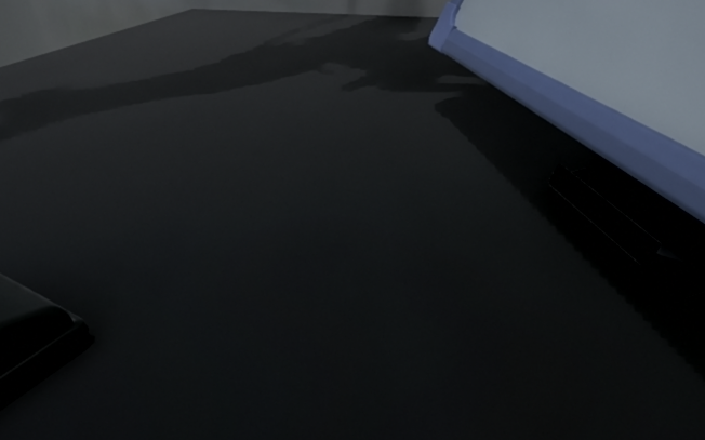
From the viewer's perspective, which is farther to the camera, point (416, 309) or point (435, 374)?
point (416, 309)

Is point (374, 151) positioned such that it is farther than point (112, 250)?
Yes

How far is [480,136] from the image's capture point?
9.90 inches

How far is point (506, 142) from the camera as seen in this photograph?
0.24 meters

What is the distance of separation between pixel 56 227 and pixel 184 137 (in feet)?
0.30

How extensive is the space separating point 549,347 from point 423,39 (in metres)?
0.32

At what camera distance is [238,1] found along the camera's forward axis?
2.160 feet

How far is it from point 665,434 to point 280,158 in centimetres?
20.8

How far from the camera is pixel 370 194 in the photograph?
226mm

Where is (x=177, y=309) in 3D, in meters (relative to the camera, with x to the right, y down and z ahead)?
(-0.055, 0.029, 0.186)

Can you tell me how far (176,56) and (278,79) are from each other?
0.536 ft

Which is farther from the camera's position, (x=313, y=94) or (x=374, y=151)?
(x=313, y=94)

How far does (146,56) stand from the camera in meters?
0.54

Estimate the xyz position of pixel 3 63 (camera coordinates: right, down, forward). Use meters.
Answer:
(-0.863, -0.389, 1.527)

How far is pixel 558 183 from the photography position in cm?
17.7

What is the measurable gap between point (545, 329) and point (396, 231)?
0.07 m

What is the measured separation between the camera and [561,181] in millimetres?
176

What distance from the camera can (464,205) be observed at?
0.20 metres

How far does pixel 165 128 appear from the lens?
1.144 ft

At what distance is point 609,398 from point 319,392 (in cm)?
7.0

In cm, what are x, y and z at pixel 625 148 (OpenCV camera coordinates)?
(6.6, -1.7, 13.0)

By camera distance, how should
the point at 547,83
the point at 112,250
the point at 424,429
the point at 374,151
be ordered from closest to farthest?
the point at 424,429, the point at 547,83, the point at 112,250, the point at 374,151

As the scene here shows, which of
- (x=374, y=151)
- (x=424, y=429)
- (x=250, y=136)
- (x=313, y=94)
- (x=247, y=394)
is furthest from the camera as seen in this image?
(x=313, y=94)
